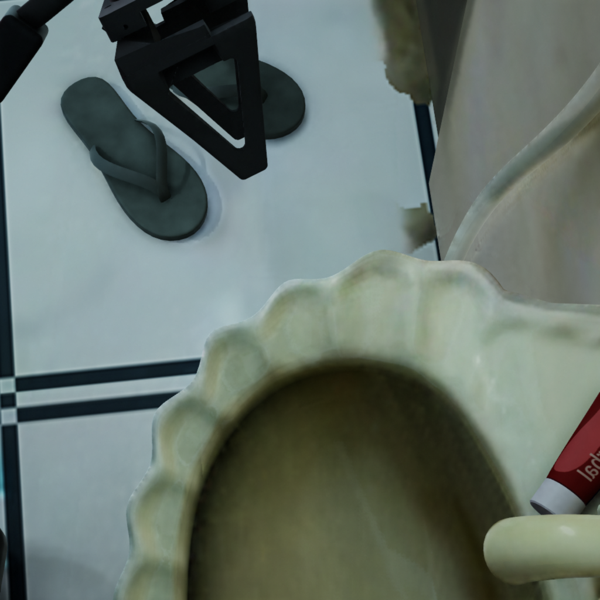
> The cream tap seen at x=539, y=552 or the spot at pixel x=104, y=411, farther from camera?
the spot at pixel x=104, y=411
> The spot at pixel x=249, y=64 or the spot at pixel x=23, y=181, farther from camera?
the spot at pixel x=23, y=181
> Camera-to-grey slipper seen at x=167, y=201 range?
6.9 feet
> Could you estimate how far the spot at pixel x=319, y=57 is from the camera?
7.2 feet
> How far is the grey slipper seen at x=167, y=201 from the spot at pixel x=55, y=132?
0.6 feet
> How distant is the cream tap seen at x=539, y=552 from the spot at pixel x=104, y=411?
3.9 feet
